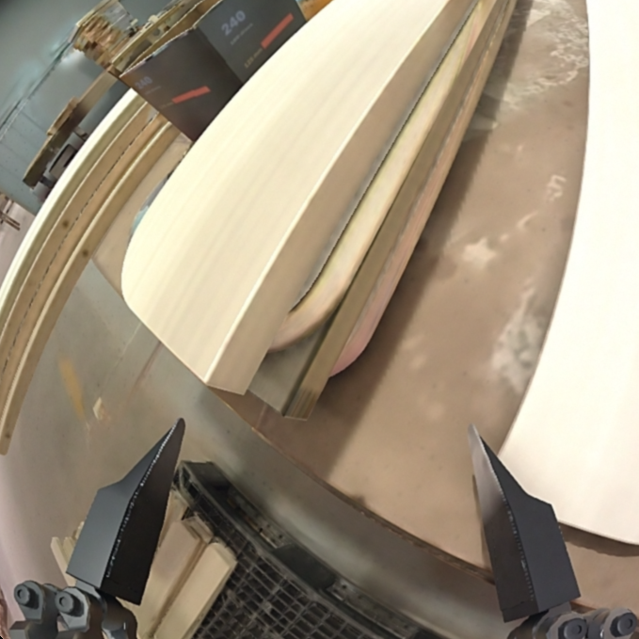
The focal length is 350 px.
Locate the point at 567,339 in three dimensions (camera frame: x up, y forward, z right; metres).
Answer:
(-0.010, 0.100, 0.087)

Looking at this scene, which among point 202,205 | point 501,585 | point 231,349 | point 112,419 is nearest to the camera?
point 501,585

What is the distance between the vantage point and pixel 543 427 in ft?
0.32

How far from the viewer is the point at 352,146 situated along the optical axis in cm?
10.4

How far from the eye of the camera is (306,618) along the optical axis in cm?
66.3

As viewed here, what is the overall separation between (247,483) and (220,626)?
0.52 meters

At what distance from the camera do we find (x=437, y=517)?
0.391 feet

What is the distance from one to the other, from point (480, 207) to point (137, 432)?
1588 mm

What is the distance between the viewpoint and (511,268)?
0.448 ft

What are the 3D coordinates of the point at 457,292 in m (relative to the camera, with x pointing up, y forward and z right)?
(0.011, 0.146, 0.062)

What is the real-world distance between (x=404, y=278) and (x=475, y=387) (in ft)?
0.20

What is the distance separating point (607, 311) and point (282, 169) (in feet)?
0.42

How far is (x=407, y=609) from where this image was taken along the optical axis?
0.68 metres

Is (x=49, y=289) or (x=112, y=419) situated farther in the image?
(x=112, y=419)

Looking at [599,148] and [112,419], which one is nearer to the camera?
[599,148]

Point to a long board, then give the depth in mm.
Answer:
(55, 305), 351 mm

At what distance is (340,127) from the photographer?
0.344 feet

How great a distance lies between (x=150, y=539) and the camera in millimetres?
74
